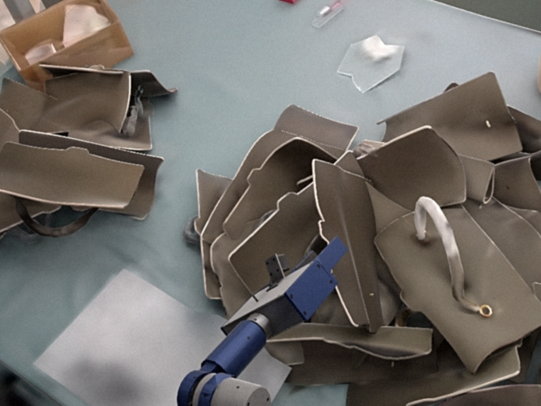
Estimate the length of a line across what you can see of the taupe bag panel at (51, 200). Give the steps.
True size ≈ 17.8 cm
Endpoints: (42, 235), (67, 148)
Size in pixels = √((67 - 42)² + (235 - 148)²) = 91 px
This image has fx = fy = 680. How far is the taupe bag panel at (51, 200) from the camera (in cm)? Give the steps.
Depth = focal length · true size / size in pixels = 680 · 17.8 / 91 = 133.0 cm
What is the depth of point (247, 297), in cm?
117.4
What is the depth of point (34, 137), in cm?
137.8
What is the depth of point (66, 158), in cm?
129.5
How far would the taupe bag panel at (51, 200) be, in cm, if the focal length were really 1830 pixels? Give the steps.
Depth = focal length · true size / size in pixels = 1830 · 17.8 / 91 = 358.0 cm
